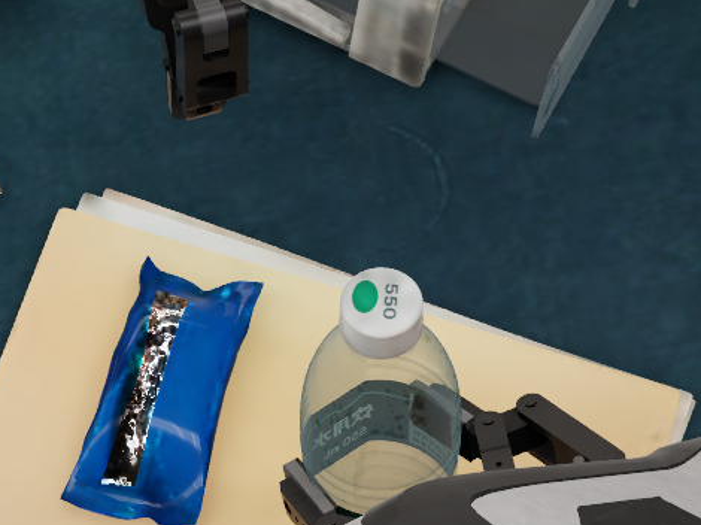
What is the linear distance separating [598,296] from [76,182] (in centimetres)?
24.7

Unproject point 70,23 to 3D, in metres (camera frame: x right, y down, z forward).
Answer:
(-0.133, -0.114, 1.750)

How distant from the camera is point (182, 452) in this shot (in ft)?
5.295

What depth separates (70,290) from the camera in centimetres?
167.0

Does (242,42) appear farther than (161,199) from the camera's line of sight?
No

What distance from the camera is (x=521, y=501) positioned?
1.138m

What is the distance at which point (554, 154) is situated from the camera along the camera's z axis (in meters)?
1.732

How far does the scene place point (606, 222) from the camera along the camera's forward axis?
1.715 meters

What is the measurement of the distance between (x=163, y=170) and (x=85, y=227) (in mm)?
50

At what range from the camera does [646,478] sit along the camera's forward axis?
3.936ft

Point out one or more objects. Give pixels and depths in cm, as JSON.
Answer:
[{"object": "blue packet", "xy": [130, 461], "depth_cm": 161.4}]

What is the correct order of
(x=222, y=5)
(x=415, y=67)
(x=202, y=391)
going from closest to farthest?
(x=222, y=5) → (x=202, y=391) → (x=415, y=67)

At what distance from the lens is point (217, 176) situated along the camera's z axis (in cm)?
171.3

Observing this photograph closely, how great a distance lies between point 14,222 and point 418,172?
0.190m

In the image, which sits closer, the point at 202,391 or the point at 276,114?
the point at 202,391

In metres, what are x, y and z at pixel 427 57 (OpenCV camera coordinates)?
(0.036, -0.096, 1.725)

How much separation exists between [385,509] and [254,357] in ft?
1.815

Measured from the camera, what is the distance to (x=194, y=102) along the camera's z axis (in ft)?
4.438
